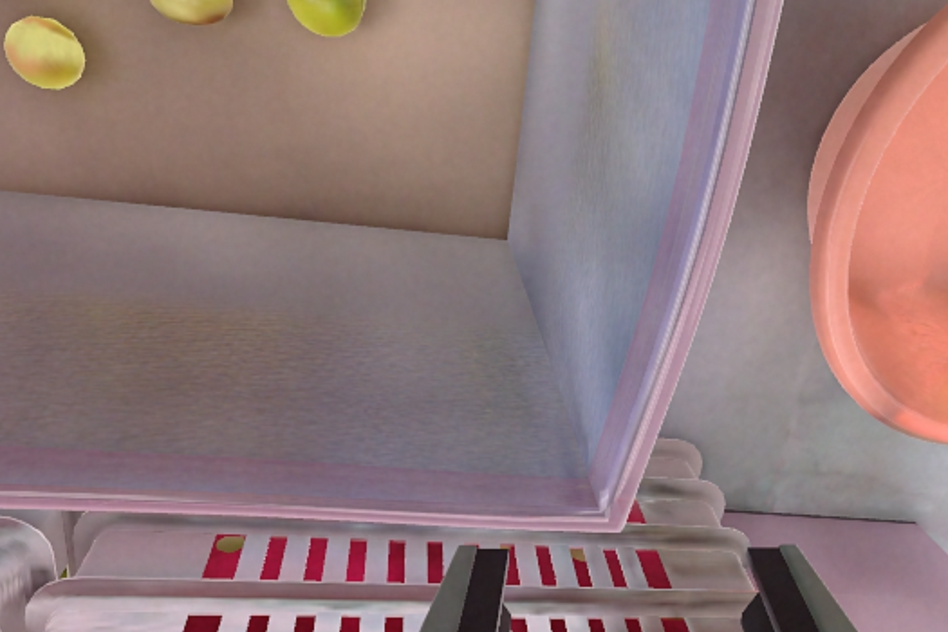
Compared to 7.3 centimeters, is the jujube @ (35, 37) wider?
No.

